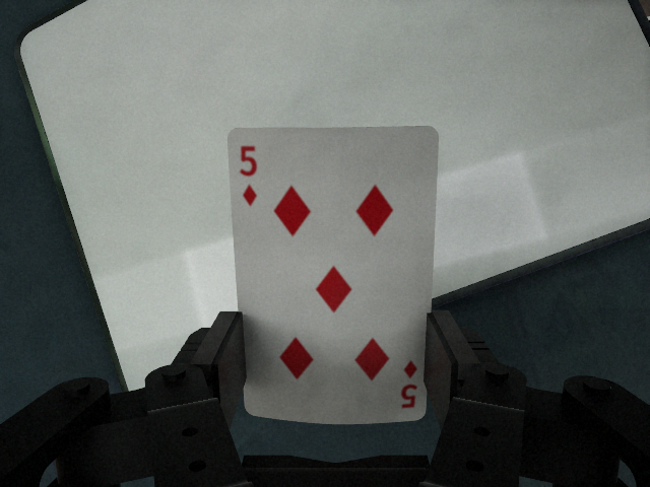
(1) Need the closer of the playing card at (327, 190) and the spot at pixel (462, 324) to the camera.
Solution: The playing card at (327, 190) is closer to the camera.
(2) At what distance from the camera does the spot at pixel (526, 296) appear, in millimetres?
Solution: The camera is 246 millimetres from the spot at pixel (526, 296).
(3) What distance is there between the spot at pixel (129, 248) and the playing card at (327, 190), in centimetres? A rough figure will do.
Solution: roughly 18 centimetres
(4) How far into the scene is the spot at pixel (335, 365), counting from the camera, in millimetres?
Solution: Maybe 152 millimetres.
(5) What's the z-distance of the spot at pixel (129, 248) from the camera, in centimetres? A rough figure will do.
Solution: 29 centimetres, roughly.
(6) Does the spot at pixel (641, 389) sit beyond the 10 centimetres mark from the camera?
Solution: yep
